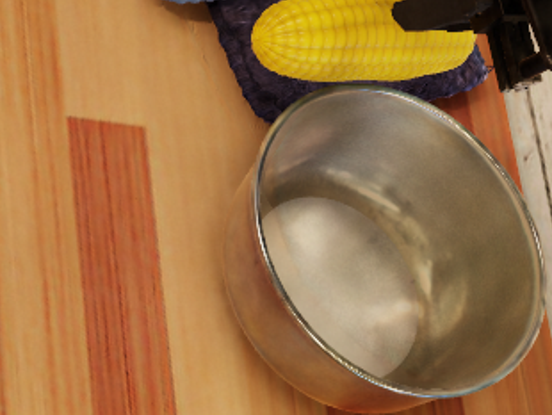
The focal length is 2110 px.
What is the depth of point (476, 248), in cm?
76.4
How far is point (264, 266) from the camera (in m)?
0.67
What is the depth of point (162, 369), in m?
0.69
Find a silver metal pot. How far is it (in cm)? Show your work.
Location: (405, 223)
Endpoints: (240, 183), (536, 336)
Span in pixels = sqrt((536 - 240)**2 + (336 - 183)**2) = 333 px
Physical span ~ 11.7 cm
Distance from the camera = focal length * physical span / span in pixels = 2110 * 11.7 / 333 = 74.1 cm
